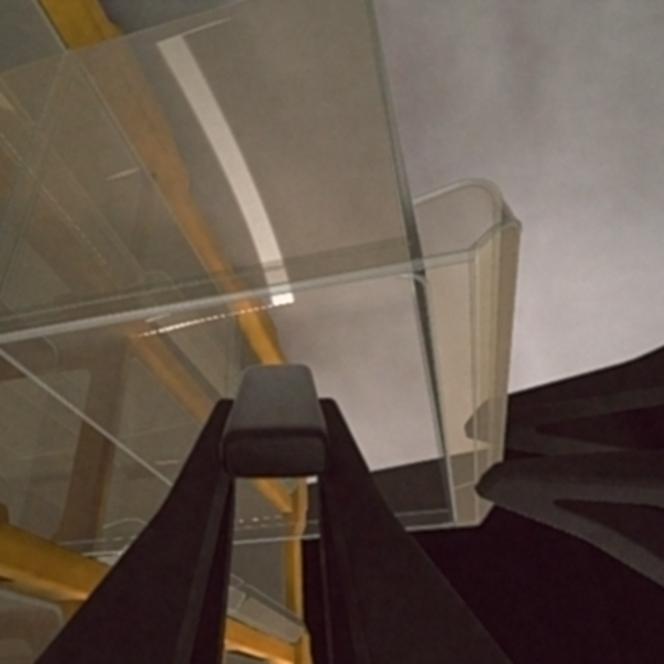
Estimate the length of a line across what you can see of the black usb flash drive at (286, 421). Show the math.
Physical span ≈ 1.7 cm
Edge pixels: (227, 421), (325, 421)
Apparent span = 325 - 227 = 98 px
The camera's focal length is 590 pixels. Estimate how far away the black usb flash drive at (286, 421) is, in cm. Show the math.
Distance from the camera = focal length * physical span / apparent span = 590 * 1.7 / 98 = 10.2 cm
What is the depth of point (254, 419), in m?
0.10
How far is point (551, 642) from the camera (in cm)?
125.5
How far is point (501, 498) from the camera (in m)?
0.13
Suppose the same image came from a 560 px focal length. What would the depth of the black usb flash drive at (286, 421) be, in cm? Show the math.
Distance from the camera = focal length * physical span / apparent span = 560 * 1.7 / 98 = 9.7 cm
